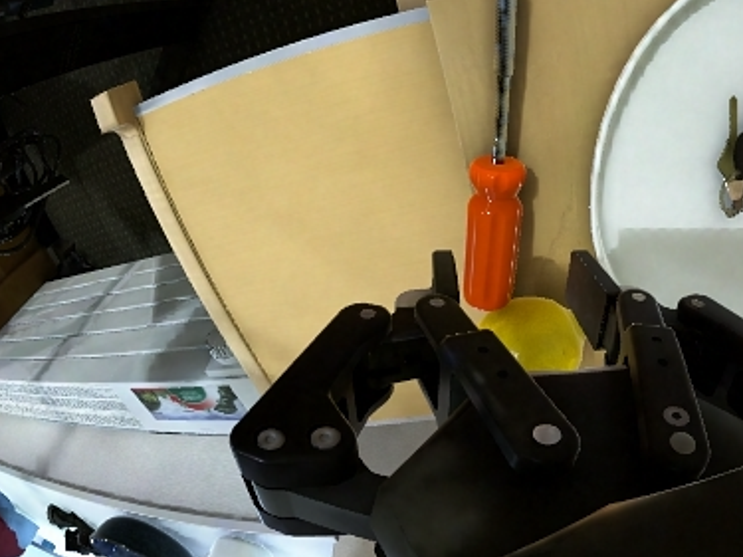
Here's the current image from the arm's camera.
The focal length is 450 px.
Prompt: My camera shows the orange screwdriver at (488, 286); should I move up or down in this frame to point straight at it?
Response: Down.

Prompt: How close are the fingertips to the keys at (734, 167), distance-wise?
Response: 0.170 m.

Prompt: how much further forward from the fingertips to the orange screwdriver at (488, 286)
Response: 0.068 m.

